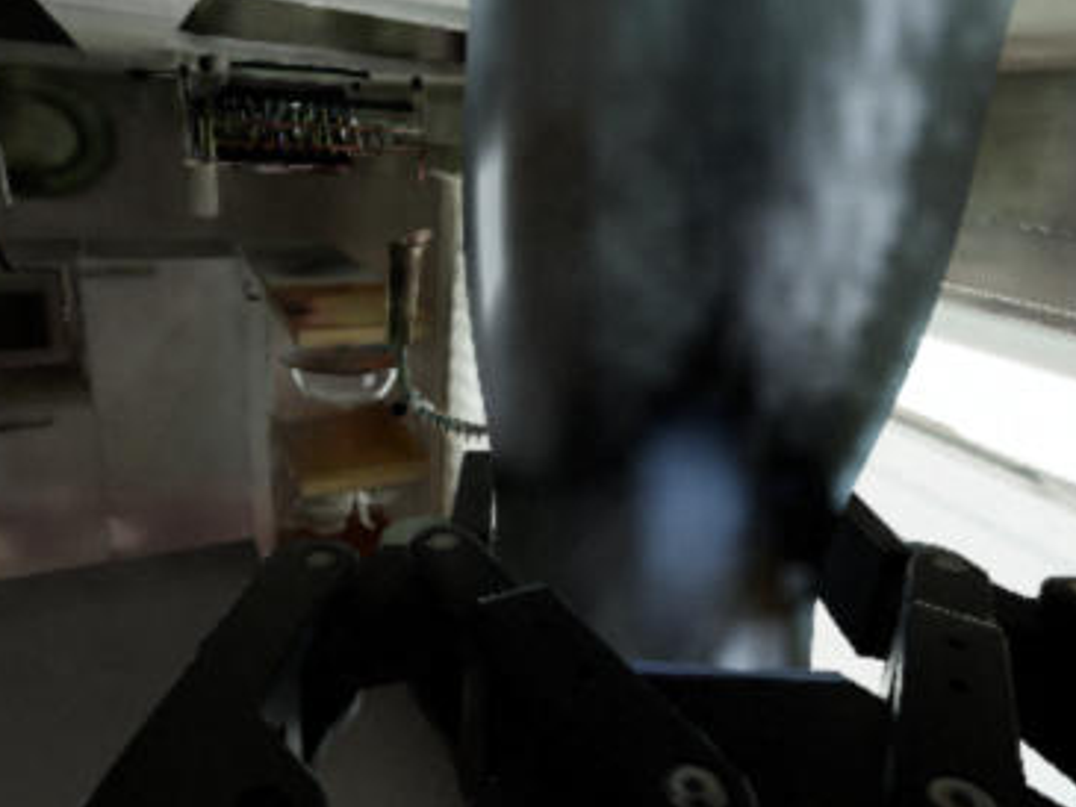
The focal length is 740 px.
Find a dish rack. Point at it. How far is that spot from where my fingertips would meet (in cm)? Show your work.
Where the fingertips would meet: at (638, 488), depth ≈ 17.2 cm
Dish rack: at (228, 107), depth ≈ 136.8 cm
Forward = object depth − fingertip depth = 136.8 − 17.2 = 119.6 cm
Right of the fingertips ≈ -57.4 cm
Down from the fingertips ≈ -51.0 cm
Distance = √(forward² + right² + down²) = √(119.6² + (-57.4)² + (-51.0)²) = 142.1 cm
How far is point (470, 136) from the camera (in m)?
0.116
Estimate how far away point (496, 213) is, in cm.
11.0
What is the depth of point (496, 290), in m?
0.114
